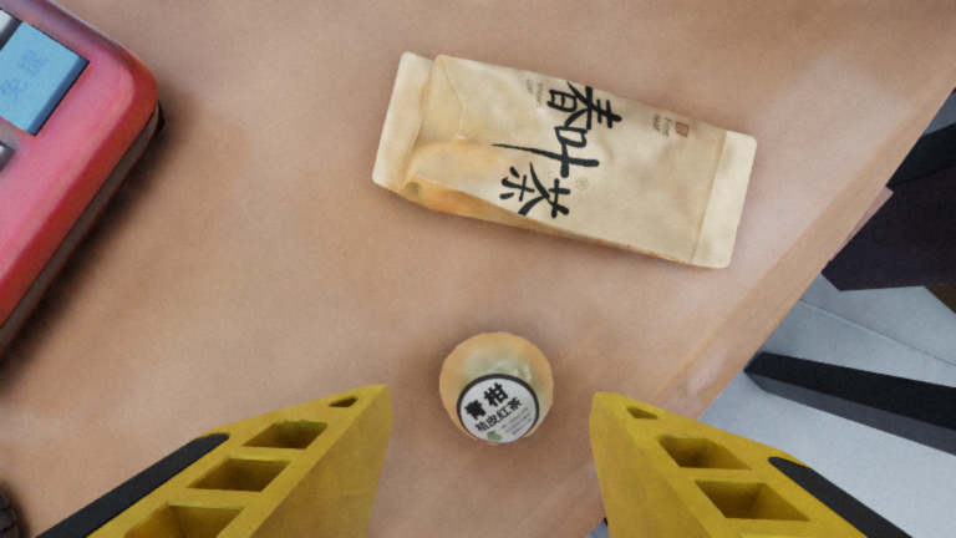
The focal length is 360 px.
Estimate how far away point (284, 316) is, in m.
0.142
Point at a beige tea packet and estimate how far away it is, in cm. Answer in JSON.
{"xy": [700, 172], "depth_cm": 13.1}
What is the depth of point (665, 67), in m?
0.144
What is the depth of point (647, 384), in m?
0.133
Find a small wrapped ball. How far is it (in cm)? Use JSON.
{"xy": [515, 381], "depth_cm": 10.3}
